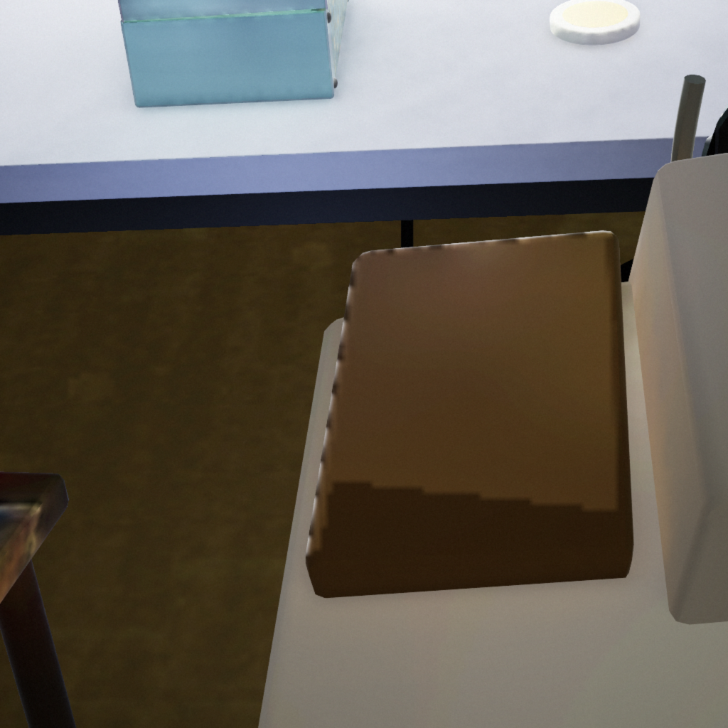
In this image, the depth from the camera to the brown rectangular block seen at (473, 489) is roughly 31 centimeters.
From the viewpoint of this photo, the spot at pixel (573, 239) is 36 centimeters away.
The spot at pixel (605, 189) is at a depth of 95 centimeters.
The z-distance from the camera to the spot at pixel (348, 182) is 92 centimeters.
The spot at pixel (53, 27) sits 108 centimeters from the camera.
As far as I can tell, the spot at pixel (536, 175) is 91 centimeters from the camera.
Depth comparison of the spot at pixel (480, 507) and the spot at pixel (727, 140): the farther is the spot at pixel (727, 140).
